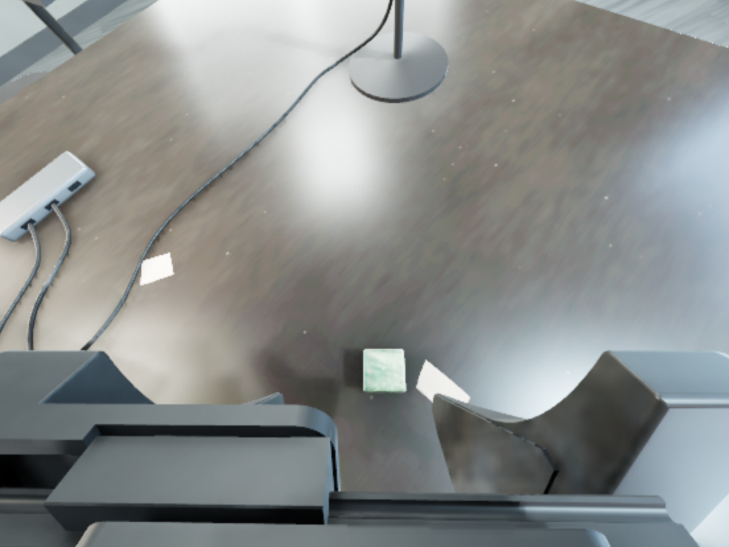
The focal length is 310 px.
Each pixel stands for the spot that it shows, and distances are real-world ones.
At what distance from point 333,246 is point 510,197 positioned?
17.7cm

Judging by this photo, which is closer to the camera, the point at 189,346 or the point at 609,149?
the point at 189,346

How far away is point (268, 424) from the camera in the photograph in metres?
0.04

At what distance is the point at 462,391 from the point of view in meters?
0.24

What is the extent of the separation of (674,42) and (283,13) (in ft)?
1.61

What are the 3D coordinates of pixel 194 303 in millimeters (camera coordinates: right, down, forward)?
(-159, 27, 285)

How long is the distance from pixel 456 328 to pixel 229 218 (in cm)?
24.5

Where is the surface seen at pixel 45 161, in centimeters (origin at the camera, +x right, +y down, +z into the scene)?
(-39.3, -13.7, 36.6)

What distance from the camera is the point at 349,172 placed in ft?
1.08

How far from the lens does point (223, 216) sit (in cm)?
31.9

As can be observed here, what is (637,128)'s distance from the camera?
12.87 inches

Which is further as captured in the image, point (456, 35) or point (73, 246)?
point (456, 35)

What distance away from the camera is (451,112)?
35.1 centimetres

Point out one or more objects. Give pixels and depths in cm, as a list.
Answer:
- grey rectangular box (8, 217): 31.5 cm
- green square block (391, 361): 22.7 cm

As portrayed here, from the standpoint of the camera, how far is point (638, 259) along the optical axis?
10.86 inches

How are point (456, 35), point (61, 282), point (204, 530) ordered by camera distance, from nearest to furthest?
point (204, 530) → point (61, 282) → point (456, 35)

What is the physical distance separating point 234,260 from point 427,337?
194 millimetres

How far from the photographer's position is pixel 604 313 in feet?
0.86
